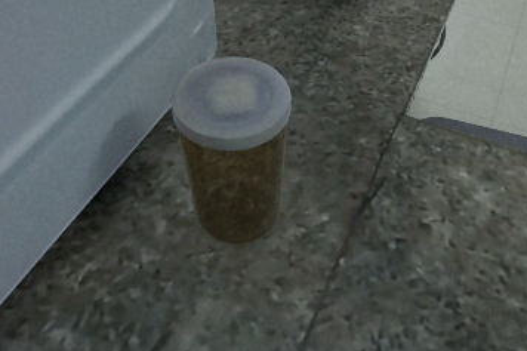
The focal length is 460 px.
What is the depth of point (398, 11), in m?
0.518
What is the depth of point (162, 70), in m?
0.343
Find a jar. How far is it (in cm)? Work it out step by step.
Location: (242, 202)
Edge pixels: (191, 188), (282, 182)
Apparent span = sqrt((282 - 191)^2 + (188 - 182)^2) = 91 px
True span: about 6.0 cm
Depth = focal length * true span / apparent span = 460 * 6.0 / 91 = 30.3 cm
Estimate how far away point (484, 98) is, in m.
1.666
